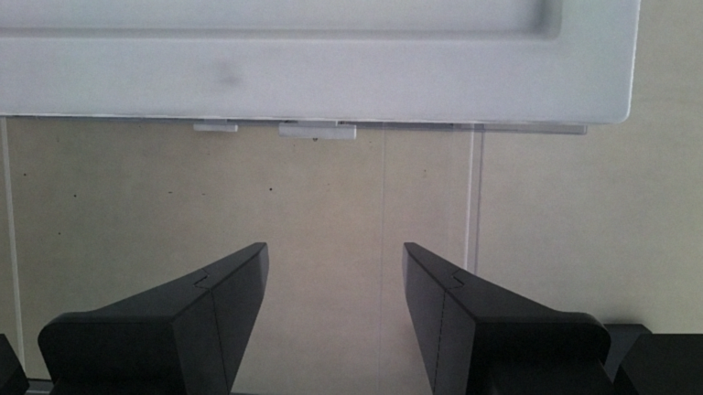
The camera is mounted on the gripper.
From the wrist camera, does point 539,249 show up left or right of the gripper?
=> Looks like right.
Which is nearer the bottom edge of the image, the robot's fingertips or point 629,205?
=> The robot's fingertips are nearer the bottom of the image than point 629,205.
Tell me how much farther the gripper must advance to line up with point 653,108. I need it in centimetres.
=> Something like 18.9 centimetres.
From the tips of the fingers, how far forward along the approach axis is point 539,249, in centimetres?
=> Roughly 15.9 centimetres ahead of the tips.
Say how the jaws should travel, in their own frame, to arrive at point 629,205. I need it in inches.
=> It's 8.0 inches right, 2.8 inches down and 6.6 inches forward in the gripper's frame.
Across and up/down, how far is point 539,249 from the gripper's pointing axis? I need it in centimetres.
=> In the gripper's own frame, pointing the fingers straight at point 539,249 calls for a shift of 14.3 centimetres right and 10.5 centimetres down.
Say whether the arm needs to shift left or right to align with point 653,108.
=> Going by the photo, right.
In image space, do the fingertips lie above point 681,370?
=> Yep.
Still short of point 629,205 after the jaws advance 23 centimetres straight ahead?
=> nope
